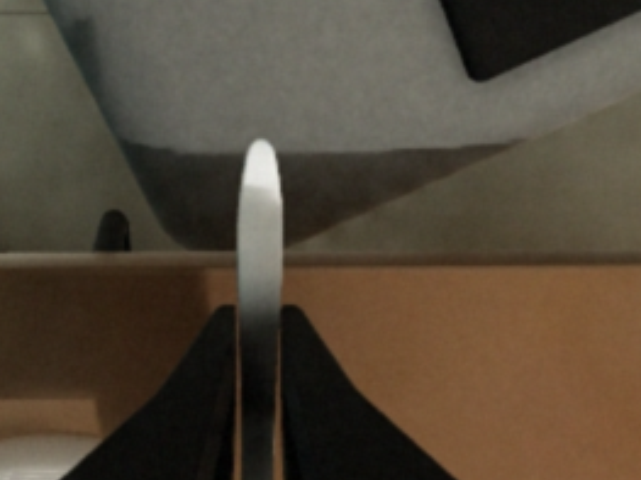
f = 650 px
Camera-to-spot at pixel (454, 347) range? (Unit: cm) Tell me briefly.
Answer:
Somewhere near 17.4 cm.
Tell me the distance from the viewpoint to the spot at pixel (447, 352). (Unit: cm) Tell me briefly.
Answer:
17.4 cm.
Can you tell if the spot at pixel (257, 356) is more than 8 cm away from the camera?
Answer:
Yes
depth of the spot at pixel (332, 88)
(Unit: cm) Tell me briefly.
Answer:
The depth is 23.7 cm.
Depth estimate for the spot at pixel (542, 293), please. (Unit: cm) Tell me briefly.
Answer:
The depth is 17.2 cm.
